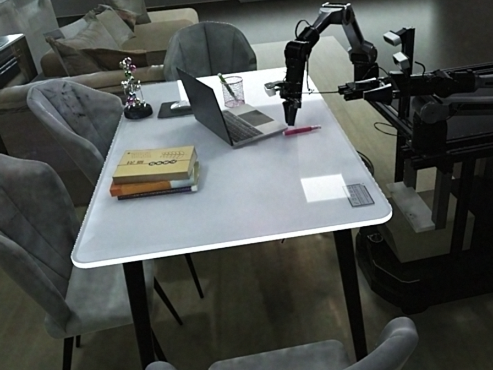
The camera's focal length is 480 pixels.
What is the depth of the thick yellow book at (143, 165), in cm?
129.4
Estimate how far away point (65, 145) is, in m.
1.622
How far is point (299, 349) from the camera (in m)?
1.170
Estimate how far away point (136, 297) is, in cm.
123.7
